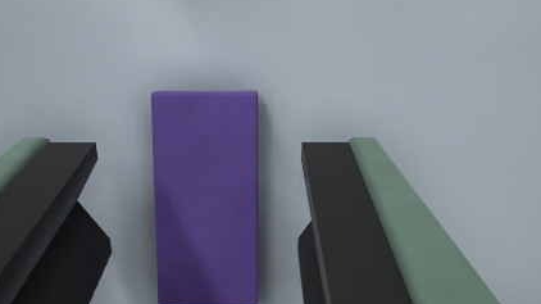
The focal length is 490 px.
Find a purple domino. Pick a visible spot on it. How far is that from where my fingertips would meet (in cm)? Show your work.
Where the fingertips would meet: pixel (201, 200), depth ≈ 8.2 cm
Purple domino: pixel (189, 250), depth ≈ 9.9 cm
Forward = object depth - fingertip depth = 9.9 - 8.2 = 1.7 cm
Right of the fingertips ≈ -0.5 cm
Down from the fingertips ≈ 1.2 cm
Distance = √(forward² + right² + down²) = √(1.7² + (-0.5)² + 1.2²) = 2.1 cm
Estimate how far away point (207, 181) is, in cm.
9.7
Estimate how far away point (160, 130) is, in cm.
9.5
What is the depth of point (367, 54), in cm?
10.0
